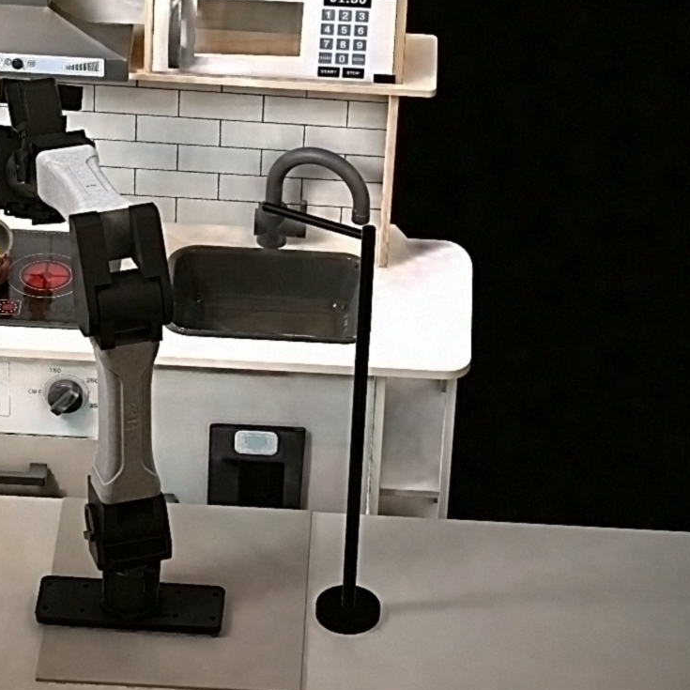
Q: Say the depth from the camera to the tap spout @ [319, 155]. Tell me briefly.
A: 4.20 metres or so.
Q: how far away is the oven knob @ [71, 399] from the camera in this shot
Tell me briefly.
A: 4.12 metres, roughly.
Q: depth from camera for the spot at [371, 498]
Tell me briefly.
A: Looks like 4.23 metres.
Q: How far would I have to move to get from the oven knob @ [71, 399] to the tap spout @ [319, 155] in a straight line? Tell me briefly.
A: 0.40 metres
